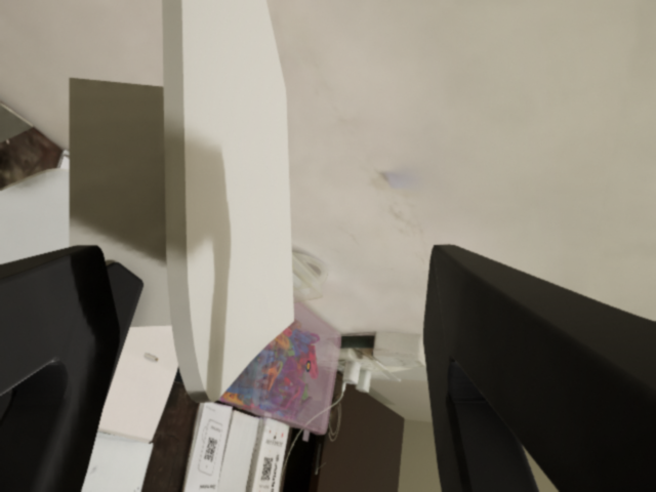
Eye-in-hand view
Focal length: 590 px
From the camera, how far is the white rectangular qr block located at (204,458)? Roughly is fine.
Answer: approx. 82 cm
I'm checking: the white charger located at (350,378) further than 60 cm from the camera? (yes/no)
Answer: yes
What depth does the camera see pixel (323,449) at? Roughly is fine.
Answer: approx. 125 cm
Estimate depth: pixel (57,332). Roughly is fine.
Answer: approx. 6 cm
What is the Euclidean distance between the white rectangular qr block located at (204,458) and the white charger located at (350,378)? Roughly is fine.
Answer: approx. 43 cm
Estimate the depth separation of pixel (147,146) relative to pixel (205,392). Roughly is fine.
Answer: approx. 18 cm
How far is pixel (57,332) away from pixel (147,146)? Roughly is fine.
Answer: approx. 20 cm
distance from camera to pixel (56,263)? Roughly is fine.
Answer: approx. 6 cm
